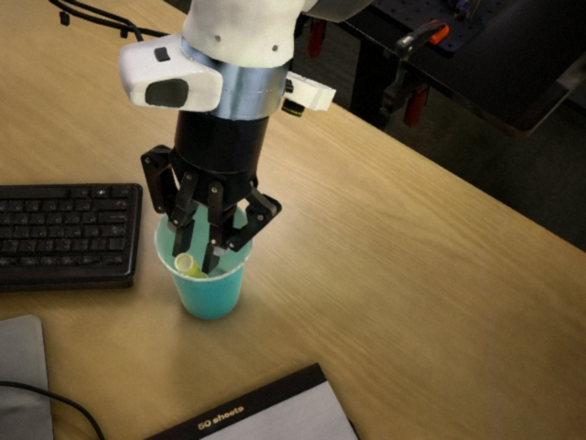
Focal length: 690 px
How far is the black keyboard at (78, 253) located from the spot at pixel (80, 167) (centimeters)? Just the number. 13.9
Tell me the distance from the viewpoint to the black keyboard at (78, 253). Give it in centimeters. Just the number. 75.8
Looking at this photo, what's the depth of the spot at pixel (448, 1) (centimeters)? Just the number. 102.7
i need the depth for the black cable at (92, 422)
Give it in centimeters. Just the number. 66.3
